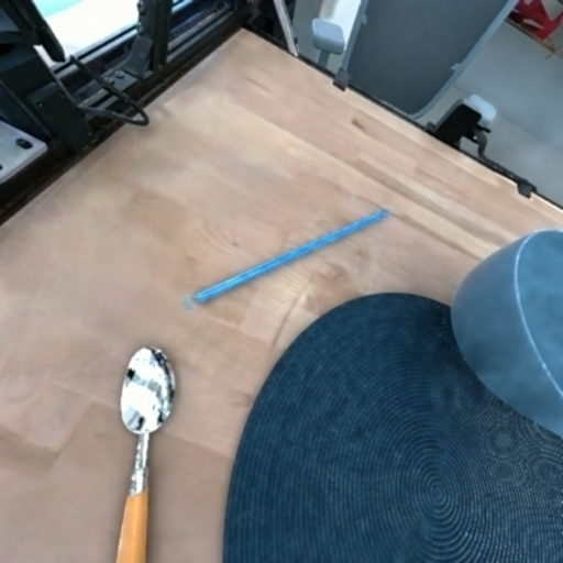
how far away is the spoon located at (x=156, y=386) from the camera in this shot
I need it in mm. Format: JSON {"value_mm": 151}
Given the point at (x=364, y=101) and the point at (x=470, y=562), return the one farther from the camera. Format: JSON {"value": "point at (x=364, y=101)"}
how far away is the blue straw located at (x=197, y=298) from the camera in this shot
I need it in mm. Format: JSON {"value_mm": 172}
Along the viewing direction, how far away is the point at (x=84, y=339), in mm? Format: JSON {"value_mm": 152}
